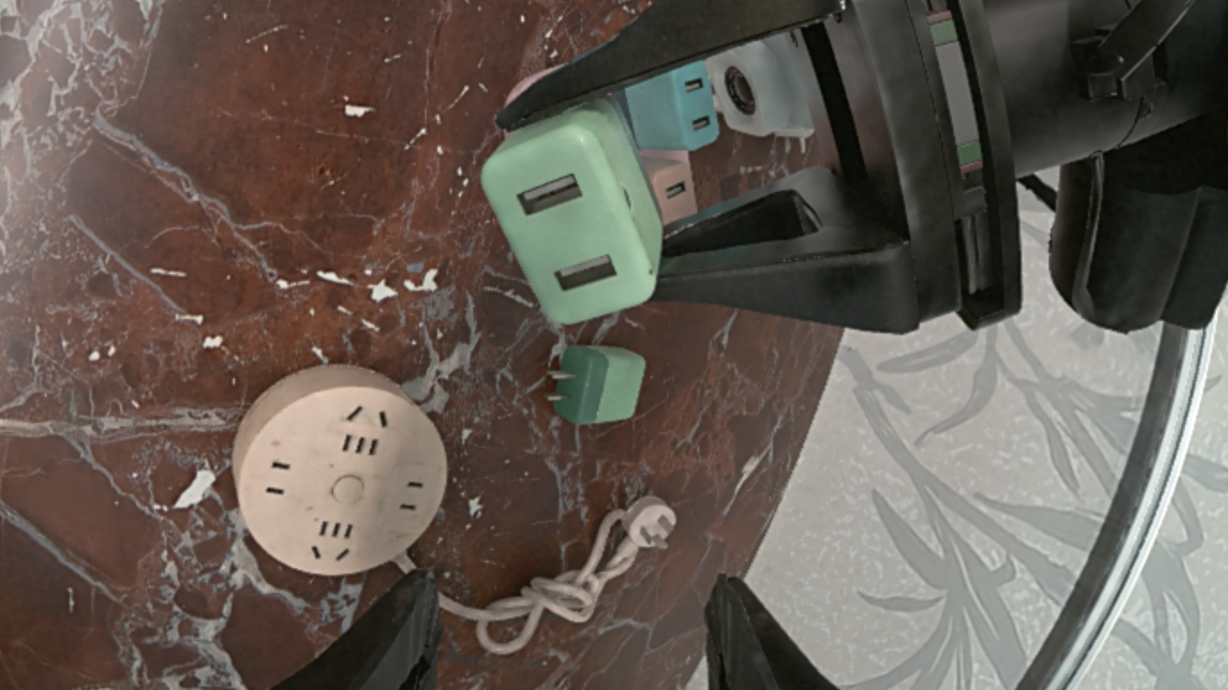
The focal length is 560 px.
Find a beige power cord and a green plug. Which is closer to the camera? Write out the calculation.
Beige power cord: at (651, 515), depth ~ 36.8 cm
Green plug: at (597, 386), depth ~ 30.5 cm
Depths: 30.5 < 36.8
Closer: green plug
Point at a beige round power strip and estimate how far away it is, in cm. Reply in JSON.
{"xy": [345, 454], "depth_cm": 22.1}
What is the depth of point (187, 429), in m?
0.201
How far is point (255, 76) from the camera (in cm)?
19.2
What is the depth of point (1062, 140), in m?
0.084
